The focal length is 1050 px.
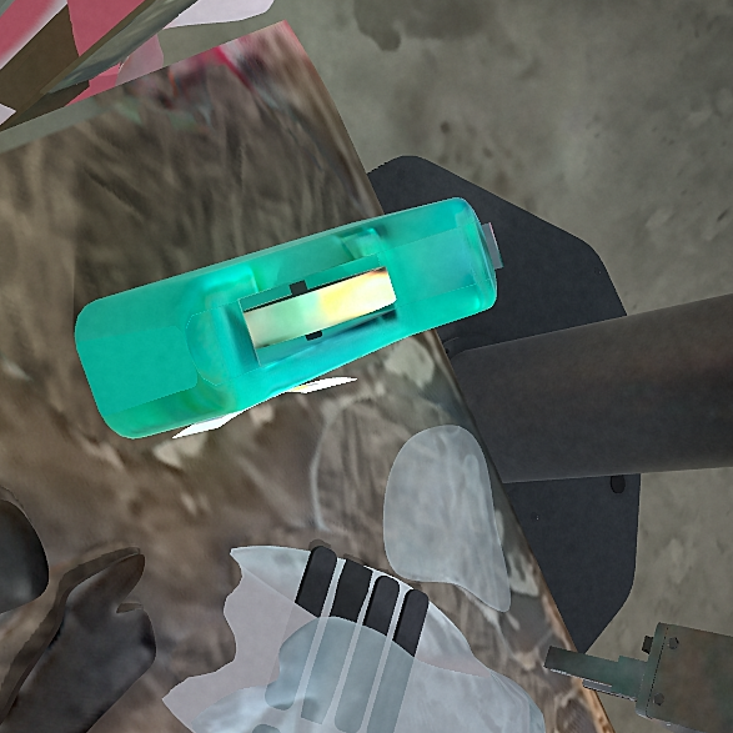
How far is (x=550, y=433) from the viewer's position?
3.435 ft

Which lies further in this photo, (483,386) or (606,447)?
(483,386)

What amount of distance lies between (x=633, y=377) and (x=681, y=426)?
0.063 m

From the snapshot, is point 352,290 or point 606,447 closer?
point 352,290

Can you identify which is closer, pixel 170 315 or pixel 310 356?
pixel 170 315

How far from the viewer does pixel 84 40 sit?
1.726 feet

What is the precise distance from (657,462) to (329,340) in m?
0.587

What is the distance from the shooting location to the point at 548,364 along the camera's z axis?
105.2 cm

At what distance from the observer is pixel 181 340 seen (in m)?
0.429

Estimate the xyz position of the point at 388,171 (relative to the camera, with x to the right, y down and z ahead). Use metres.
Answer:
(0.026, -0.223, 1.200)

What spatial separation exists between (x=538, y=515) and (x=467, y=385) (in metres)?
0.235

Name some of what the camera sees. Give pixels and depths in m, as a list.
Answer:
- green tape dispenser [212,361]: 0.429 m
- small translucent plastic bag [438,486]: 0.617 m

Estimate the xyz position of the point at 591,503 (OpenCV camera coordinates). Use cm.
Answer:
(28.8, 17.6, 134.0)

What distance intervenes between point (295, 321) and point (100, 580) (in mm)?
157

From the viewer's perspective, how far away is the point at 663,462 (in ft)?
3.227

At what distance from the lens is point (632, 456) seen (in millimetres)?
996

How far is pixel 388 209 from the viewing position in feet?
3.910

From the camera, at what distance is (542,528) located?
127.7 cm
